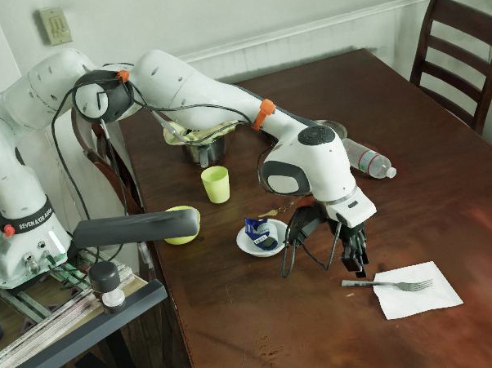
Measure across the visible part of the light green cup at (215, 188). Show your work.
Real span: about 10.4 cm
Edges: (214, 166), (216, 202)
Span in the image = sqrt((216 - 214)^2 + (202 - 166)^2) = 36 px
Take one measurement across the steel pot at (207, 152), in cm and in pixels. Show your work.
Real span: about 13.3 cm
Edges: (184, 158), (226, 148)
Span in the image = sqrt((226 - 184)^2 + (158 - 148)^2) = 43 px
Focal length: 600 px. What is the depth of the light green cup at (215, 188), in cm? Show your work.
Depth = focal length * real span / span in the image = 600 * 10.4 / 36 = 173.3 cm
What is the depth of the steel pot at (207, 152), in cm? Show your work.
Depth = focal length * real span / span in the image = 600 * 13.3 / 43 = 185.6 cm
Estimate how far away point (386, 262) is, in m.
1.419
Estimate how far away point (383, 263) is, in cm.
141.8
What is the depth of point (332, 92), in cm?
210.0
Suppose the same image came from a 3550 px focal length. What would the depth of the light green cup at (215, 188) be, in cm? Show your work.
Depth = focal length * real span / span in the image = 3550 * 10.4 / 36 = 1025.6 cm
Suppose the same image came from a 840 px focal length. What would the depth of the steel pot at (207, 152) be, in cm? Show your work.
Depth = focal length * real span / span in the image = 840 * 13.3 / 43 = 259.8 cm
